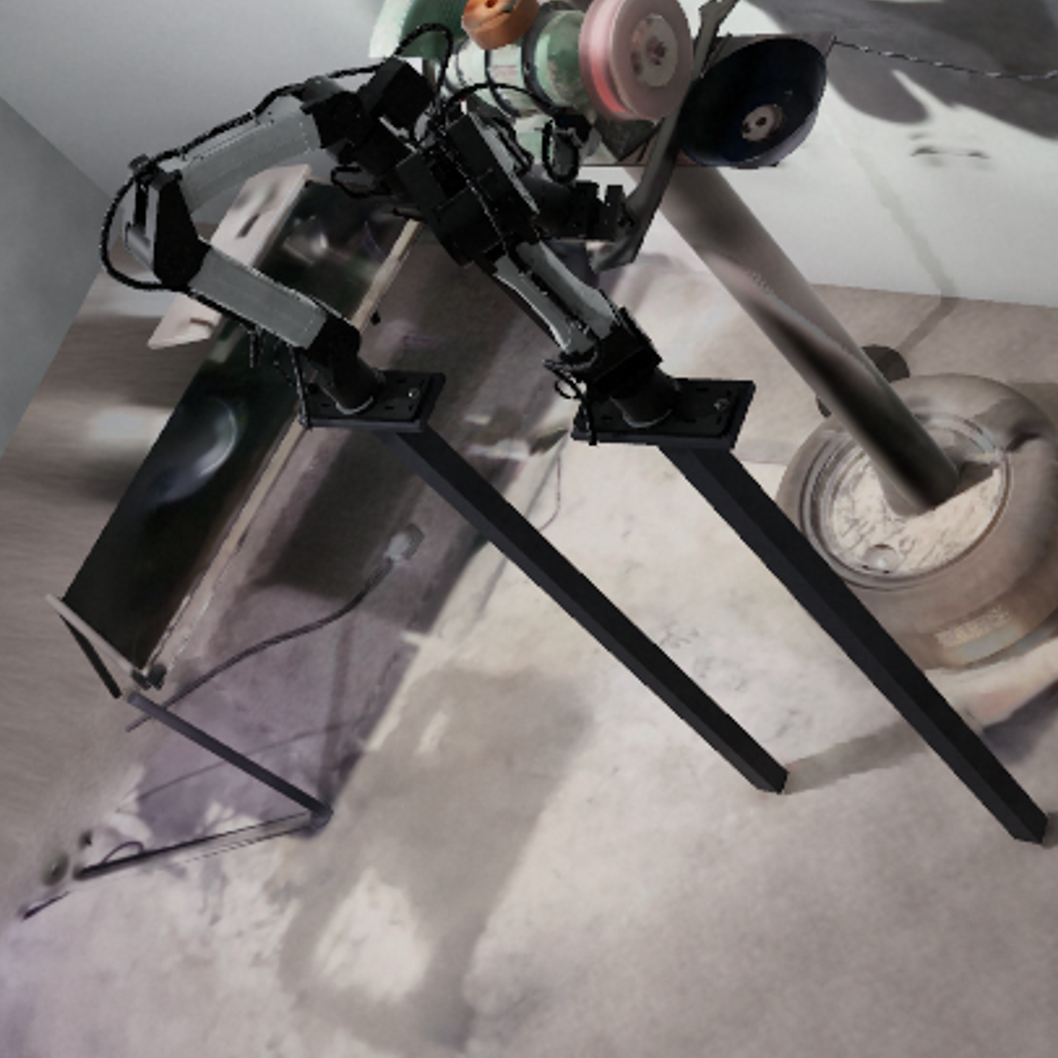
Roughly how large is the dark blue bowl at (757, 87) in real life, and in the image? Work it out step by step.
Physical size ≈ 19.1 cm
Opposite edges: (697, 163), (813, 47)
Size in the image = √((813 - 697)² + (163 - 47)²) = 164 px
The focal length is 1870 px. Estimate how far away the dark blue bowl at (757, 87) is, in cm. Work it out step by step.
Depth = focal length · physical size / size in the image = 1870 · 19.1 / 164 = 217.8 cm
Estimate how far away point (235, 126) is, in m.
2.104
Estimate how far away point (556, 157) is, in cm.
217.1
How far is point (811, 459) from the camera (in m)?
3.216
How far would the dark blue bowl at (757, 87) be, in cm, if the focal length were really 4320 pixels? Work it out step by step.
Depth = focal length · physical size / size in the image = 4320 · 19.1 / 164 = 503.1 cm
